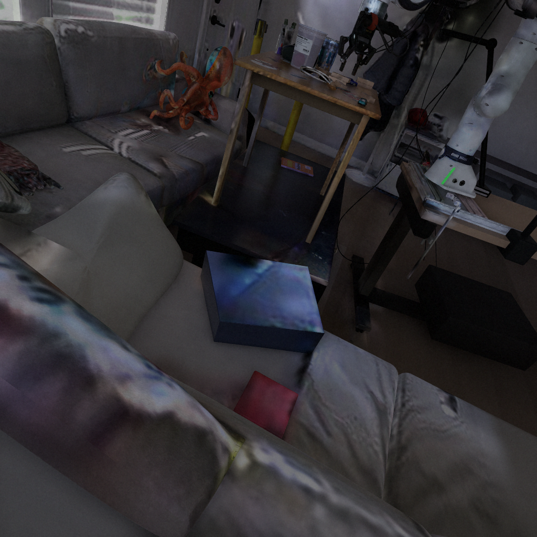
Is the barrier post at (285, 147) farther from the camera than the blue box at (239, 302), or is it the other way around? Format: JSON
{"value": "barrier post"}
For my lab report, what is the width of the blue box at (239, 302)? I need it in meters. Round it. Format: JSON
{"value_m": 0.3}
camera to the translucent plastic bucket at (308, 41) distance pls
I need it in meters. Round it. Format: JSON
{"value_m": 1.3}
